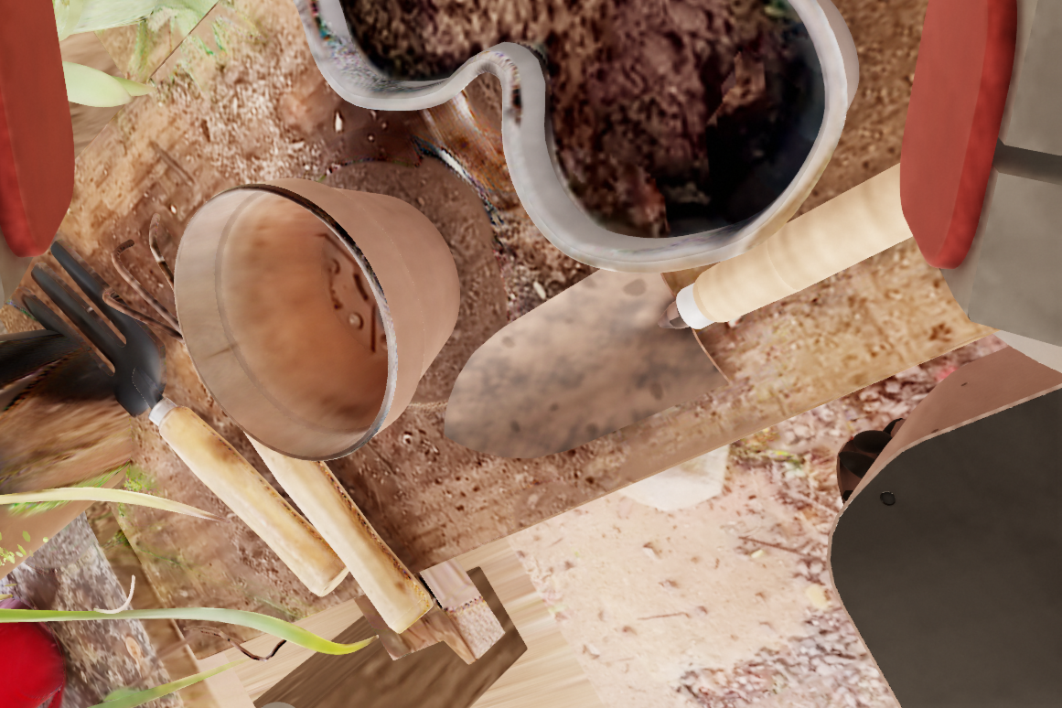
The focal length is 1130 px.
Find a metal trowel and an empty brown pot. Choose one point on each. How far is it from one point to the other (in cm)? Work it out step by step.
Metal trowel: pixel (637, 349), depth ≈ 43.7 cm
Empty brown pot: pixel (298, 355), depth ≈ 50.4 cm
Gap across the image ≈ 14.1 cm
Depth gap = 50.4 − 43.7 = 6.7 cm
Straight-line distance = √(gap across the image² + depth gap²) = √(14.1² + 6.7²) = 15.6 cm
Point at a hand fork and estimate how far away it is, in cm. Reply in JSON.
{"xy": [148, 358], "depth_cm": 59.9}
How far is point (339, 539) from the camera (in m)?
0.536
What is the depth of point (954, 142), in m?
0.115
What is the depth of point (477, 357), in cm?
47.5
